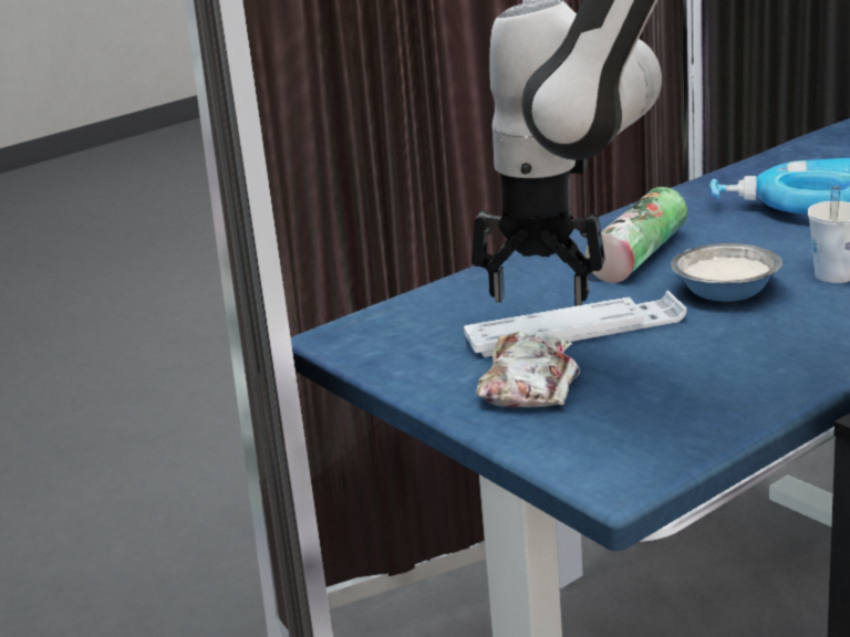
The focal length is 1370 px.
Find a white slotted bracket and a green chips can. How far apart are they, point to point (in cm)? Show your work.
White slotted bracket: at (626, 316), depth ≈ 165.6 cm
Green chips can: at (640, 232), depth ≈ 180.0 cm
Gap across the image ≈ 11.7 cm
Depth gap = 180.0 - 165.6 = 14.4 cm
Total distance = √(gap across the image² + depth gap²) = √(11.7² + 14.4²) = 18.6 cm
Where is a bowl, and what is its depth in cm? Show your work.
Pixel: (713, 290)
Opposite edges: (676, 272), (774, 272)
Apparent size = 774 - 676 = 98 px
True size ≈ 11.8 cm
Distance from the camera = focal length × true size / apparent size = 1370 × 11.8 / 98 = 165.0 cm
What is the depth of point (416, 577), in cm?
229.1
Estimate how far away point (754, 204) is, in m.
2.017
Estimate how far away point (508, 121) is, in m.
1.450
